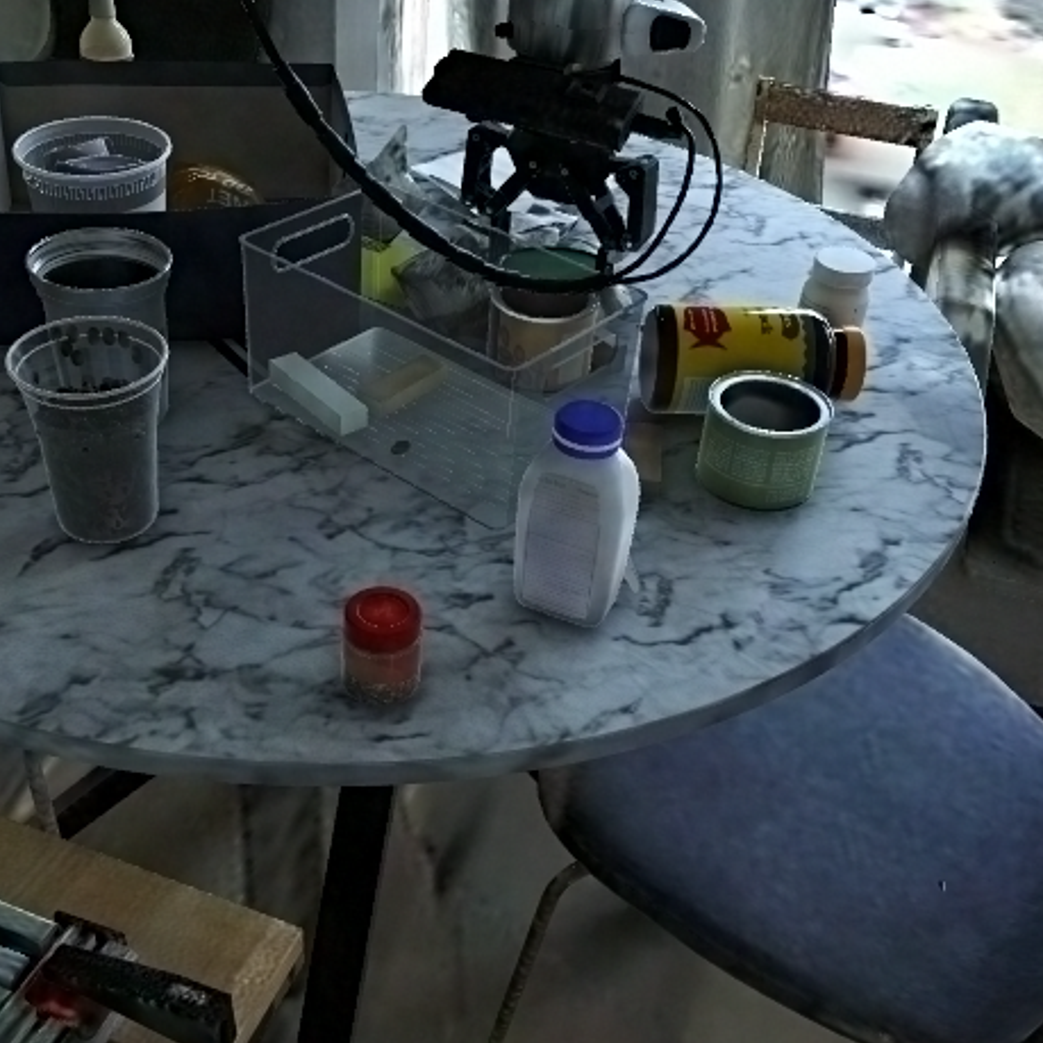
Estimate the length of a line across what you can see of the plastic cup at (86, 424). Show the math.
Actual size: about 14.4 cm
Opposite edges: (86, 315), (86, 542)
Size in pixels = 542 - 315 = 227 px
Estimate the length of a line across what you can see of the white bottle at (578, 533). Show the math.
Actual size: about 6.9 cm
Opposite edges: (516, 525), (631, 541)
Size in pixels = sqrt((631 - 516)^2 + (541 - 525)^2) = 116 px
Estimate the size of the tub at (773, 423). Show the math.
Actual size: about 8.0 cm
Opposite edges: (704, 426), (820, 455)
Size in pixels = sqrt((820 - 704)^2 + (455 - 426)^2) = 120 px
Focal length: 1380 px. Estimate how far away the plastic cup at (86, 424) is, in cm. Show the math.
Depth = focal length * actual size / size in pixels = 1380 * 14.4 / 227 = 87.5 cm
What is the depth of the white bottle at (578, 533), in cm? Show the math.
Depth = focal length * actual size / size in pixels = 1380 * 6.9 / 116 = 82.1 cm
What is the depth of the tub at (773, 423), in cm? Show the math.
Depth = focal length * actual size / size in pixels = 1380 * 8.0 / 120 = 92.0 cm
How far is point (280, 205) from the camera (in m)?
1.030
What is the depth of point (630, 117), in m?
0.861
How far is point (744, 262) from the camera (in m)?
1.265
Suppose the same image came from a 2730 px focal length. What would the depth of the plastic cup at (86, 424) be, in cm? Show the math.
Depth = focal length * actual size / size in pixels = 2730 * 14.4 / 227 = 173.2 cm
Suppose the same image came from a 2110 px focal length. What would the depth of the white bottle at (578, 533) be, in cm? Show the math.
Depth = focal length * actual size / size in pixels = 2110 * 6.9 / 116 = 125.5 cm
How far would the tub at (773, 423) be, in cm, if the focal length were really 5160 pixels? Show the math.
Depth = focal length * actual size / size in pixels = 5160 * 8.0 / 120 = 344.0 cm
